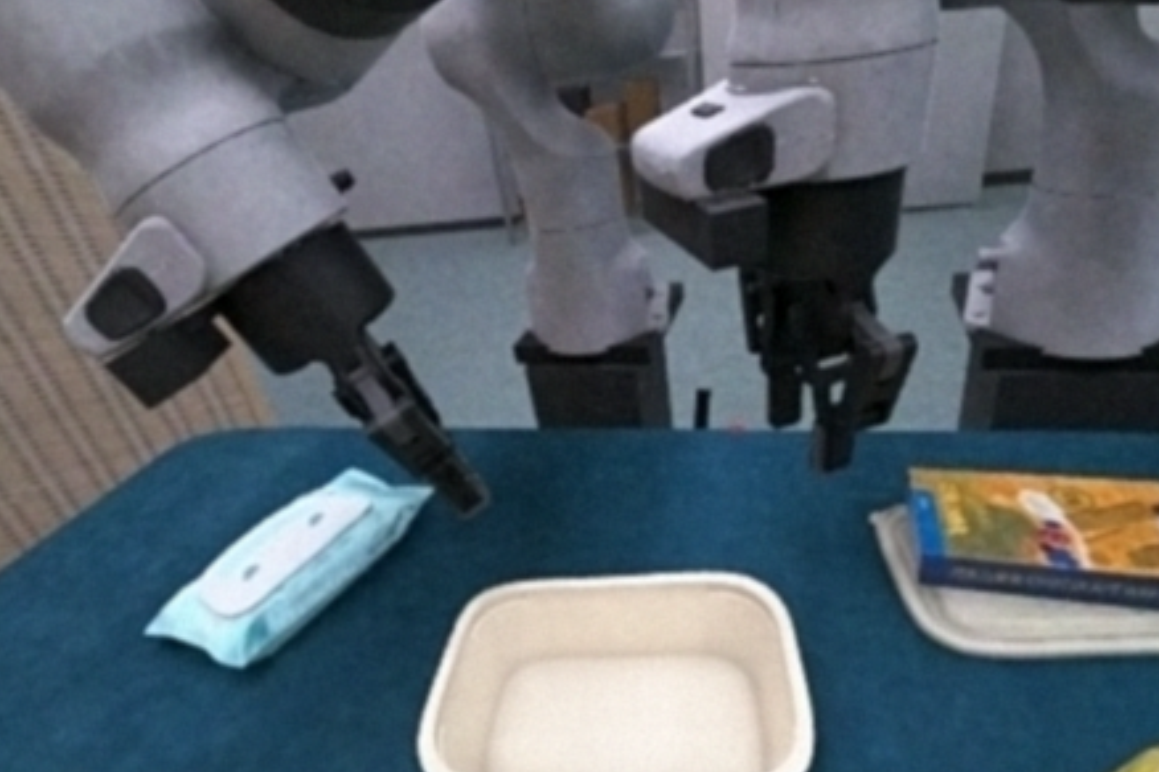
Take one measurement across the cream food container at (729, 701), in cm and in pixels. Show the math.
True size ≈ 18.7 cm
Opposite edges: (429, 698), (806, 692)
Apparent size = √((806 − 429)² + (698 − 692)²) = 377 px
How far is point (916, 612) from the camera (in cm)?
38.6
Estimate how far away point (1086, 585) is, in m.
0.368
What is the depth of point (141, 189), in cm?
26.2
